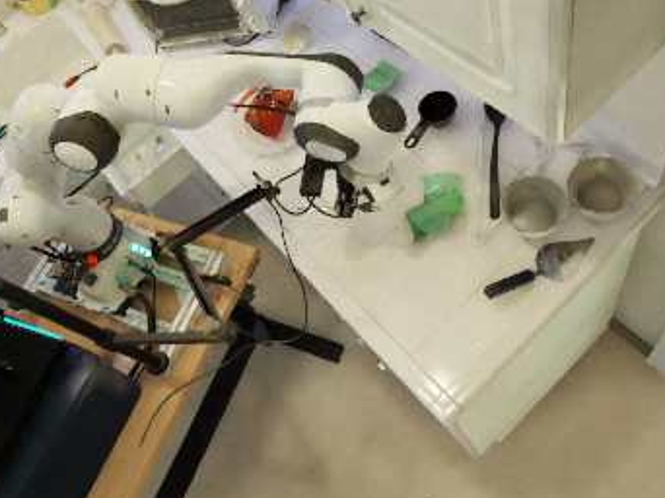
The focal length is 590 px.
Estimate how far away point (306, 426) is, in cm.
202.7
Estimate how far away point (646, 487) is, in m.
1.713
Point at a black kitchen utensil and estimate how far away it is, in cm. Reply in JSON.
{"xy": [432, 115], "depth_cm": 138.0}
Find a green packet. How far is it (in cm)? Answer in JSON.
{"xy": [438, 187], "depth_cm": 127.2}
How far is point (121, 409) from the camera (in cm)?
129.8
